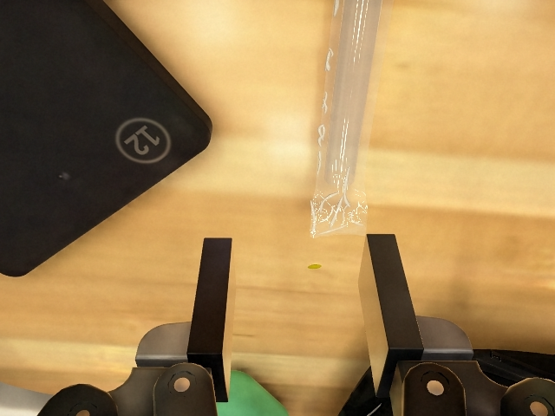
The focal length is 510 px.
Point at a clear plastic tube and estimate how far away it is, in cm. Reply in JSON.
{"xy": [355, 55], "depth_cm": 16.1}
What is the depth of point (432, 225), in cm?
22.1
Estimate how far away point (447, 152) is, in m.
0.20
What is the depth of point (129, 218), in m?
0.22
